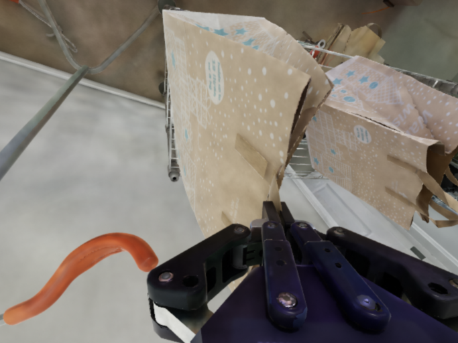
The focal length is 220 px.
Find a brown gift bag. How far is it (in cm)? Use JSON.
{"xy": [391, 158], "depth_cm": 43.7}
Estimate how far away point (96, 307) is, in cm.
43.9
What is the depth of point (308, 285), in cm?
8.4
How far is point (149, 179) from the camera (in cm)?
81.0
